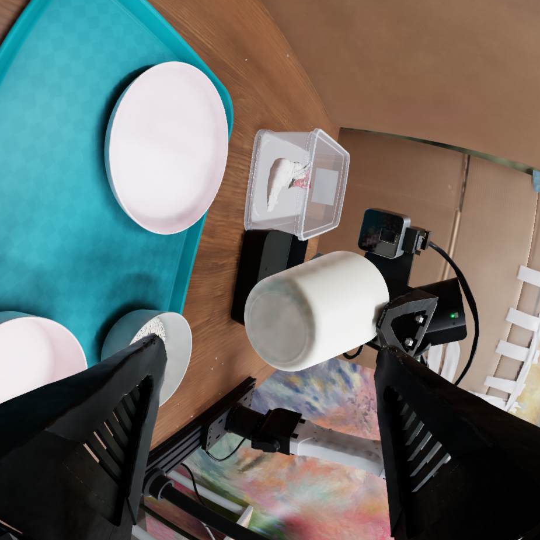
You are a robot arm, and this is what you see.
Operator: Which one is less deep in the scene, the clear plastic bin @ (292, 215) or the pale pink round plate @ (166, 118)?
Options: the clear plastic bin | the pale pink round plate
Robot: the pale pink round plate
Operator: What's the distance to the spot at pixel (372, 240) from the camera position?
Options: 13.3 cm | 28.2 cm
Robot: 28.2 cm
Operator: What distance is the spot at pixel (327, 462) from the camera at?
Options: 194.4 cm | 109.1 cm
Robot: 109.1 cm
